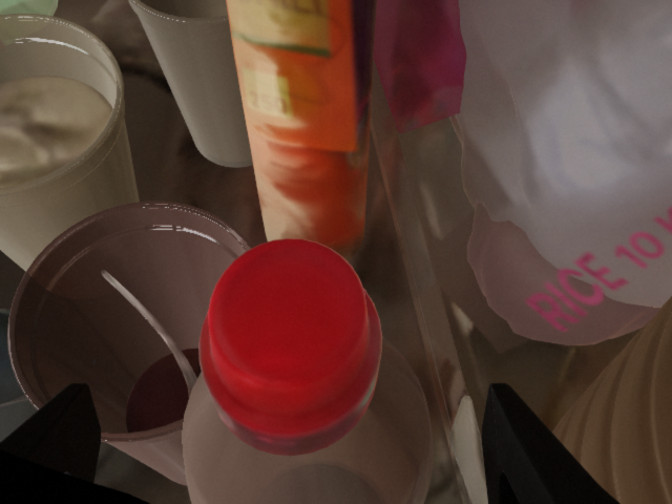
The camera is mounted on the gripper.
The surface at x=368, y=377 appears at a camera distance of 132 mm.
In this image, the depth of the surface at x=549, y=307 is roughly 463 mm.
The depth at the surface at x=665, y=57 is 302 mm.
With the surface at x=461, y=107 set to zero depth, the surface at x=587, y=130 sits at -132 mm.
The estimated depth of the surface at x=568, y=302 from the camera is 457 mm.
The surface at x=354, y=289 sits 125 mm from the camera.
